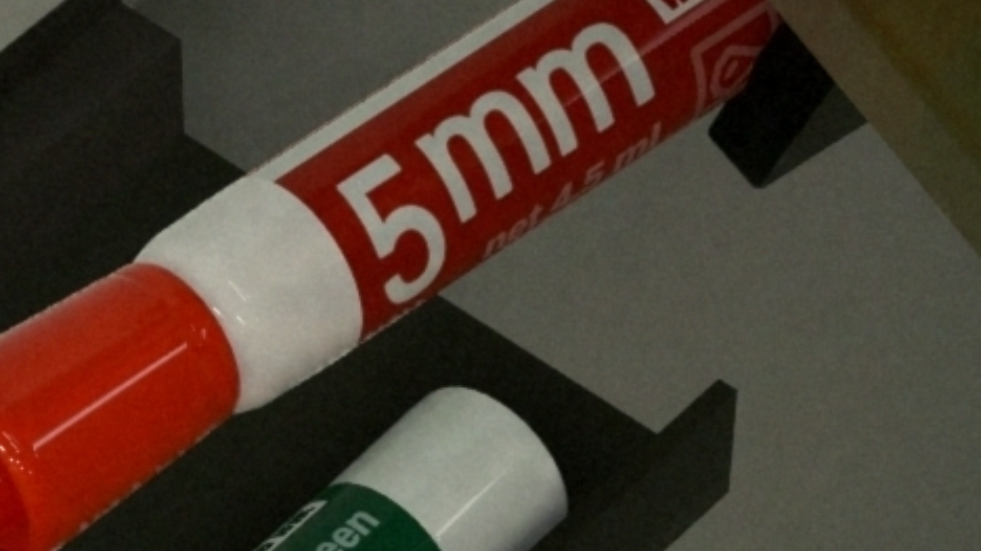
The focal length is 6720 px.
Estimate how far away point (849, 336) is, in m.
0.87
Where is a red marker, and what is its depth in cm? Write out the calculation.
Pixel: (430, 204)
Opposite edges: (410, 69), (521, 236)
Size in pixels = √((521 - 410)² + (236 - 69)²) = 201 px
True size ≈ 1.7 cm
Distance from the camera = focal length × true size / size in pixels = 6720 × 1.7 / 201 = 56.8 cm
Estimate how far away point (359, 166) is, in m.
0.57
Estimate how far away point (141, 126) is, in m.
0.67
